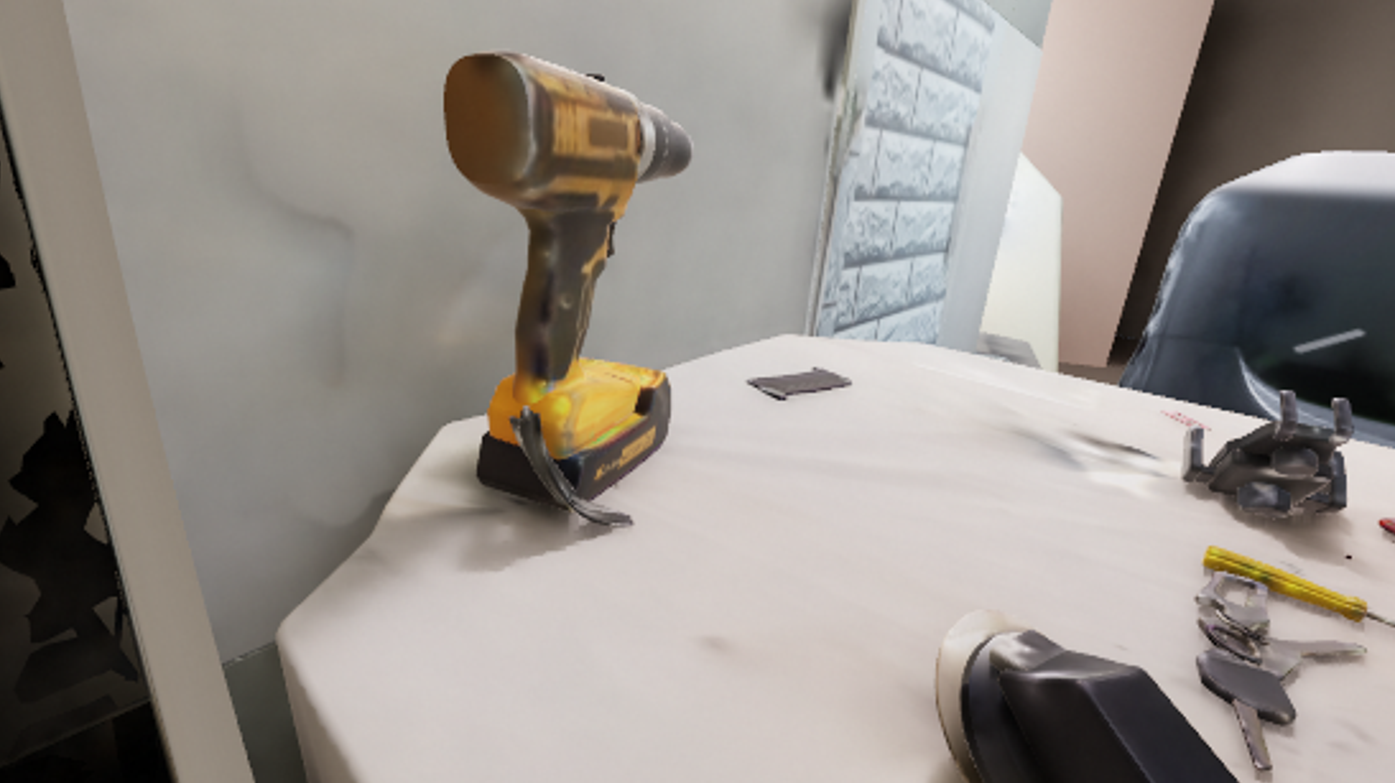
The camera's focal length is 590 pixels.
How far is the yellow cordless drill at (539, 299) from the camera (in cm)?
27.8
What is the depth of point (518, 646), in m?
0.227
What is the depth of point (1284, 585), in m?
0.287
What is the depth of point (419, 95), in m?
0.363
